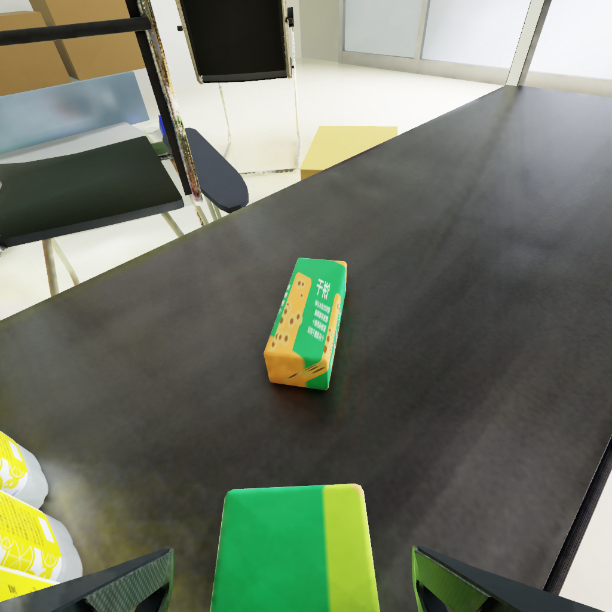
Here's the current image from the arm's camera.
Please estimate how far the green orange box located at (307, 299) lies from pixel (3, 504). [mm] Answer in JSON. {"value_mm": 233}
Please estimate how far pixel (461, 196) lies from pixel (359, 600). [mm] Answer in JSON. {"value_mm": 529}
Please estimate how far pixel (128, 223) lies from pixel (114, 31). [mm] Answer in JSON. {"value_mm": 1222}
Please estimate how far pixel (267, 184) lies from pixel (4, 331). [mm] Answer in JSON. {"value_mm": 1615}
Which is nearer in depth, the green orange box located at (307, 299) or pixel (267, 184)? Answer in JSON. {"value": "green orange box located at (307, 299)"}
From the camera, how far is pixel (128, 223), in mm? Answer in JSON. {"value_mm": 1617}
